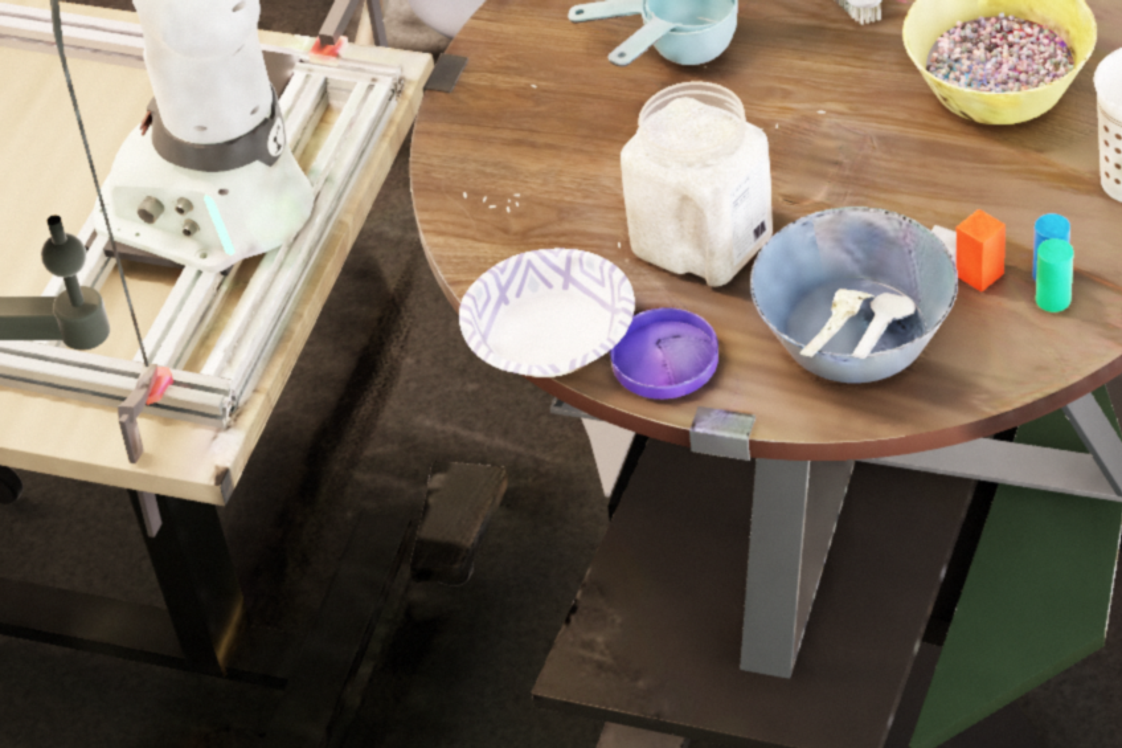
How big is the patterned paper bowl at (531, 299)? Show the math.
Physical size: about 14.9 cm
Edges: (459, 313), (633, 313)
Apparent size = 633 - 459 = 174 px
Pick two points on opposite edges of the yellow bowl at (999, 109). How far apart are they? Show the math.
Physical size: about 15.6 cm
Edges: (912, 62), (1086, 62)
Apparent size = 1086 - 912 = 174 px
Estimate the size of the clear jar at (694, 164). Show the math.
Physical size: about 16.9 cm
Edges: (689, 82), (703, 277)
Apparent size = sqrt((703 - 689)^2 + (277 - 82)^2) = 196 px
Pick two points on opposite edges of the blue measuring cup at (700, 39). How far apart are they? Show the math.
Physical size: about 7.4 cm
Edges: (665, 57), (736, 22)
Apparent size = sqrt((736 - 665)^2 + (57 - 22)^2) = 79 px
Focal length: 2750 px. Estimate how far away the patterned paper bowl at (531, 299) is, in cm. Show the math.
Distance = focal length * physical size / apparent size = 2750 * 14.9 / 174 = 235.5 cm
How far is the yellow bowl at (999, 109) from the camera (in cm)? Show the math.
Distance = focal length * physical size / apparent size = 2750 * 15.6 / 174 = 246.6 cm
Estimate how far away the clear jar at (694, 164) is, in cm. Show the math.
Distance = focal length * physical size / apparent size = 2750 * 16.9 / 196 = 237.1 cm
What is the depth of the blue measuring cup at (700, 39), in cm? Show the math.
Distance = focal length * physical size / apparent size = 2750 * 7.4 / 79 = 257.6 cm
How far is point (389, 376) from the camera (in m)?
3.832
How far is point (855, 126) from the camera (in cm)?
251.8
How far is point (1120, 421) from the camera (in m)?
3.321
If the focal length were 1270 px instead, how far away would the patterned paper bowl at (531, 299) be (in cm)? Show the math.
Distance = focal length * physical size / apparent size = 1270 * 14.9 / 174 = 108.8 cm
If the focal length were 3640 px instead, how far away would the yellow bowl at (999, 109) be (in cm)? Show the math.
Distance = focal length * physical size / apparent size = 3640 * 15.6 / 174 = 326.3 cm
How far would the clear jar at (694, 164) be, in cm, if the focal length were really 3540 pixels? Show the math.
Distance = focal length * physical size / apparent size = 3540 * 16.9 / 196 = 305.2 cm
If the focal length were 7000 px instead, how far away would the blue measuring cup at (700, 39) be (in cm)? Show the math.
Distance = focal length * physical size / apparent size = 7000 * 7.4 / 79 = 655.7 cm
